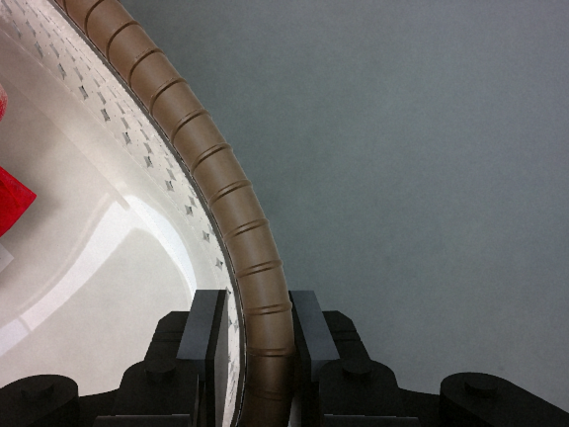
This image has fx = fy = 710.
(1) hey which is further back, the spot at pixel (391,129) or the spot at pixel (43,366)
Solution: the spot at pixel (391,129)
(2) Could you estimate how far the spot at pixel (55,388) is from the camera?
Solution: It's about 107 millimetres away.
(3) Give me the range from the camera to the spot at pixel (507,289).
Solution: 382 millimetres or so.
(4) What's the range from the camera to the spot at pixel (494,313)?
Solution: Estimated at 381 millimetres.
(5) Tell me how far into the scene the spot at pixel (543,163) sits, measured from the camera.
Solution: About 387 millimetres from the camera.
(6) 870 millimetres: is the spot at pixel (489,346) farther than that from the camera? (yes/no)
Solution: no
